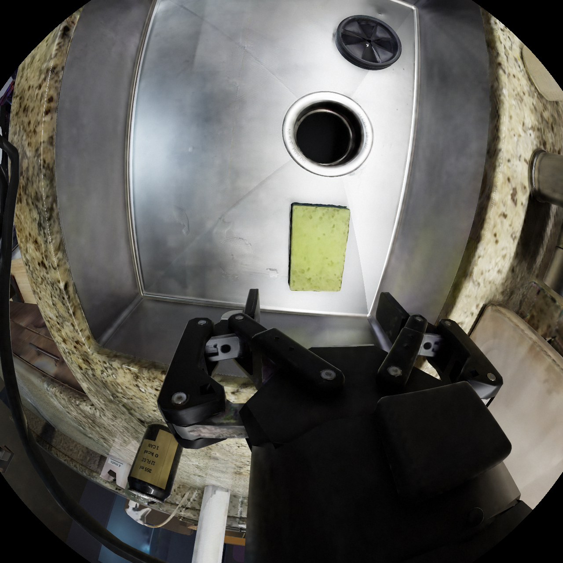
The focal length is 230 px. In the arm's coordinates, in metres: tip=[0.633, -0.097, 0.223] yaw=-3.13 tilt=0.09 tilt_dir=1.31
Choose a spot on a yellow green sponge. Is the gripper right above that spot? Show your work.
Yellow green sponge: at (328, 239)
Spot straight below the gripper: (306, 240)
Gap right in the picture ≈ 0.028 m
Gap up in the picture ≈ 0.004 m
Picture right, in the arm's axes = (cos(yaw), sin(yaw)) = (cos(-3.13), sin(-3.13)) = (-1.000, -0.012)
Picture up, in the arm's axes = (-sin(yaw), cos(yaw)) = (0.012, -1.000)
Move = gap right * picture right + gap up * picture up = 0.028 * (-1.000, -0.012) + 0.004 * (0.012, -1.000) = (-0.028, -0.004) m
Goal = tip + move = (0.633, -0.097) + (-0.028, -0.004) = (0.605, -0.101) m
Distance to move = sqrt((-0.028)^2 + (-0.004)^2) = 0.028 m
Lined up (within 0.02 m)? 0.028 >= 0.02, so no
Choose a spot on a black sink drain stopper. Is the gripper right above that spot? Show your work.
Black sink drain stopper: at (355, 40)
Spot straight below the gripper: (306, 240)
Gap right in the picture ≈ 0.055 m
Gap up in the picture ≈ 0.278 m
Picture right, in the arm's axes = (cos(yaw), sin(yaw)) = (cos(-3.13), sin(-3.13)) = (-1.000, -0.012)
Picture up, in the arm's axes = (-sin(yaw), cos(yaw)) = (0.012, -1.000)
Move = gap right * picture right + gap up * picture up = 0.055 * (-1.000, -0.012) + 0.278 * (0.012, -1.000) = (-0.052, -0.279) m
Goal = tip + move = (0.633, -0.097) + (-0.052, -0.279) = (0.581, -0.376) m
Distance to move = sqrt((-0.052)^2 + (-0.279)^2) = 0.284 m
Lined up (within 0.02 m)? 0.284 >= 0.02, so no
